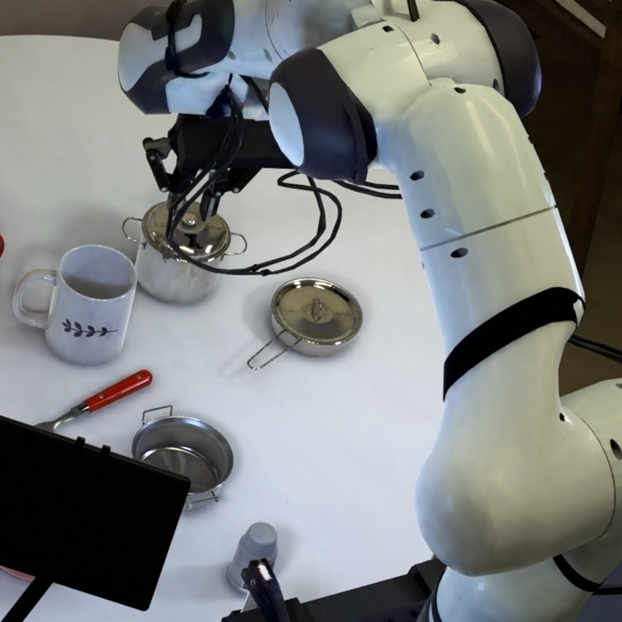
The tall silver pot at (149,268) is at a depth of 2.5 m.
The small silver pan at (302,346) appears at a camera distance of 2.5 m.
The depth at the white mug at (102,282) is 2.5 m.
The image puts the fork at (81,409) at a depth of 2.4 m.
